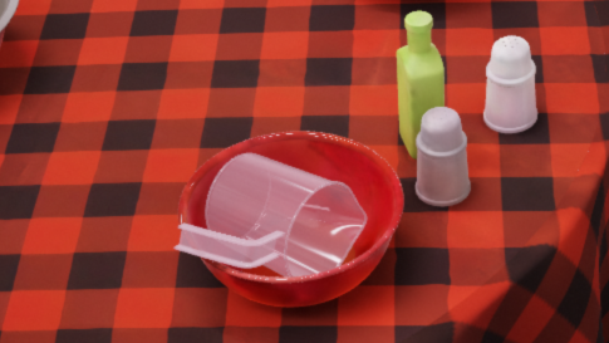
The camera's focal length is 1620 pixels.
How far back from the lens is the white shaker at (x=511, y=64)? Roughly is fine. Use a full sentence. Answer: The picture puts the white shaker at (x=511, y=64) at a depth of 1.2 m.
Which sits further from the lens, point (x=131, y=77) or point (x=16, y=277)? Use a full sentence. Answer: Of point (x=16, y=277) and point (x=131, y=77), the one farther from the camera is point (x=131, y=77).
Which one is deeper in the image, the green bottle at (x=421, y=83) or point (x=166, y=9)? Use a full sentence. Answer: Of the pair point (x=166, y=9) and the green bottle at (x=421, y=83), the one farther out is point (x=166, y=9).
